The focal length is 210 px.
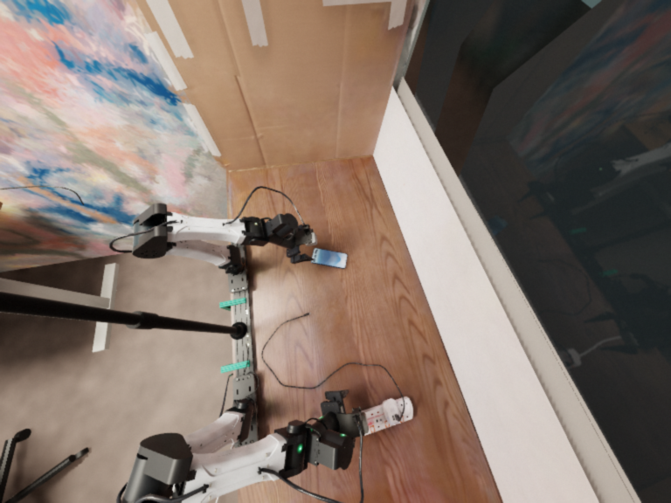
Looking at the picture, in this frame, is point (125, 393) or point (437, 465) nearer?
point (437, 465)

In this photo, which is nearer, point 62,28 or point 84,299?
point 62,28

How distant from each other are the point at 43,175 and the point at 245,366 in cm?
127.5

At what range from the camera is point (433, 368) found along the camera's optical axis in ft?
2.715

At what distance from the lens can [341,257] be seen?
38.08 inches

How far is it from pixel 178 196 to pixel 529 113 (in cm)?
156.7

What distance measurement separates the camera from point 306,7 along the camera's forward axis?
0.649 metres

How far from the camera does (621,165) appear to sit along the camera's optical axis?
353 mm

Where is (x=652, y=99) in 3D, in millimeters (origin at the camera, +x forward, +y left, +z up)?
(313, -468, 224)

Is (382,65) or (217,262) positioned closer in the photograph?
(217,262)

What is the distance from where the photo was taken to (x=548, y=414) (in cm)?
50.3

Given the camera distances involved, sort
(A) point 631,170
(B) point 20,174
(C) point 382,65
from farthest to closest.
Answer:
(B) point 20,174 > (C) point 382,65 > (A) point 631,170

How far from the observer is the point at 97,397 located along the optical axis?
52.28 inches

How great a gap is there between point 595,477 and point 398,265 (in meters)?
0.732

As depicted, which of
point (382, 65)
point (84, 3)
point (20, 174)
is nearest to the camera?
point (84, 3)

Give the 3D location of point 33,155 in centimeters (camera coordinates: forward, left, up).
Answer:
(87.7, 124.9, 39.9)

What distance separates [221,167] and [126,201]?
1.997 feet

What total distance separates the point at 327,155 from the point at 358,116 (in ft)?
0.826

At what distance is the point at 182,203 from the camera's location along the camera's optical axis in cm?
131.8

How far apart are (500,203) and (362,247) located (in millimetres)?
546

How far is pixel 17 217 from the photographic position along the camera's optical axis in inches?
45.29

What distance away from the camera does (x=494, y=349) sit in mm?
621

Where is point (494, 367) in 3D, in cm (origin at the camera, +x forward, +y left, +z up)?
(63.5, -47.5, -34.7)
